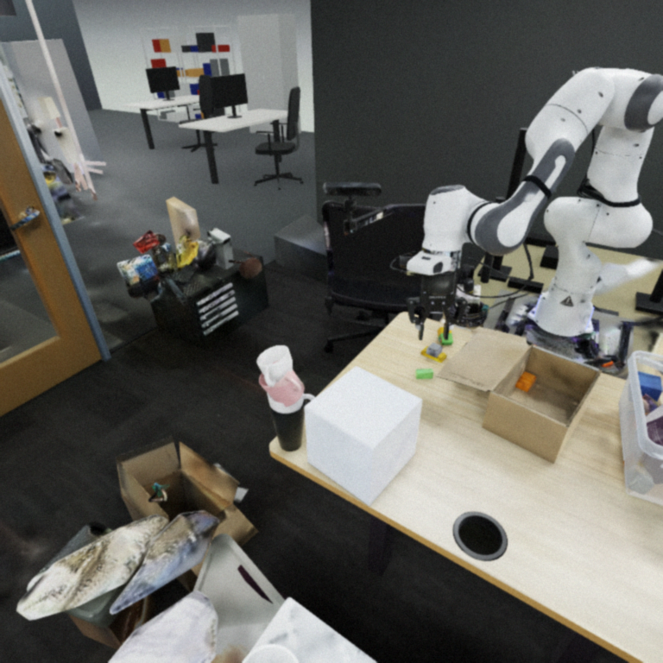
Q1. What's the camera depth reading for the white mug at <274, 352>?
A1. 866mm.

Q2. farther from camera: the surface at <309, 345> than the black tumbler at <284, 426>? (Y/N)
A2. Y.

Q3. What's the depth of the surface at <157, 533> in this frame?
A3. 1260mm.

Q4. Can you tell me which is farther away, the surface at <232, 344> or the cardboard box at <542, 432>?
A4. The surface at <232, 344>.

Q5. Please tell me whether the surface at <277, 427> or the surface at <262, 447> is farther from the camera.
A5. The surface at <262, 447>.

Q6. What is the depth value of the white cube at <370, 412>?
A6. 824mm.

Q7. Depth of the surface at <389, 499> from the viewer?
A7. 856mm.

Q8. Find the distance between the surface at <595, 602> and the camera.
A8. 699mm.

